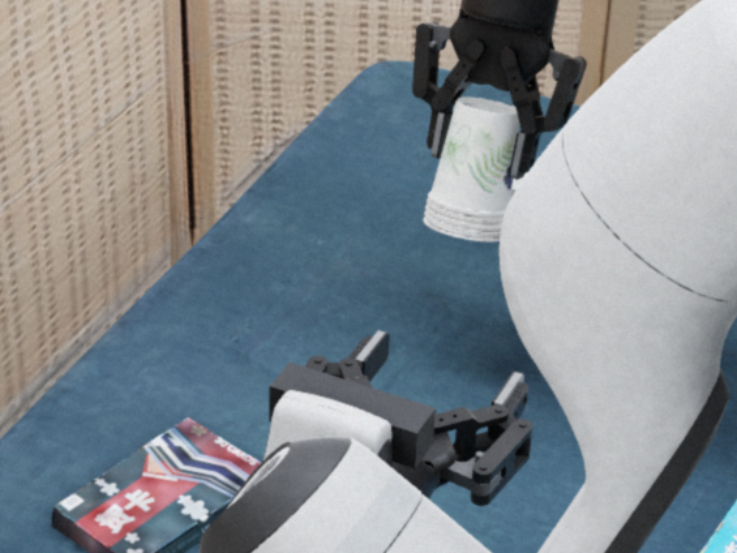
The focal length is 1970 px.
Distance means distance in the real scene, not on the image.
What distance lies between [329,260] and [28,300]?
53.4cm

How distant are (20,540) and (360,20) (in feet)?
3.291

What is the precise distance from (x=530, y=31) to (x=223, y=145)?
36.02 inches

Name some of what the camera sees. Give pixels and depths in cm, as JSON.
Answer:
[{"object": "paper cup", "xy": [455, 219], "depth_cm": 156.0}]

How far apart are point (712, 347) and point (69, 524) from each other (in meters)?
0.716

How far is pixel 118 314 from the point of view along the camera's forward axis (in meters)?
2.367

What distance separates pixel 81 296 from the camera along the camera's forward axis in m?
2.275

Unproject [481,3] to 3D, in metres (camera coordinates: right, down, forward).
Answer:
(0.087, -0.210, 1.515)

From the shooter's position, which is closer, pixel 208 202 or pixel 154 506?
pixel 154 506

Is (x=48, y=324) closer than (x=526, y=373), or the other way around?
(x=526, y=373)

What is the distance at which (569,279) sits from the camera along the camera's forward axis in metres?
0.829

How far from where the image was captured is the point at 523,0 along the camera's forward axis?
150.7cm

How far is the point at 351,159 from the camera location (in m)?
1.902

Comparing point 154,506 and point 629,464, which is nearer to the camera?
point 629,464

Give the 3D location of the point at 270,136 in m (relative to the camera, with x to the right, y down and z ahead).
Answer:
(-0.118, -0.170, 2.384)

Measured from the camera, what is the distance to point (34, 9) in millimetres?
2023

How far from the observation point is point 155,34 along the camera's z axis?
225.3 cm

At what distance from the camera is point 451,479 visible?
3.802 feet
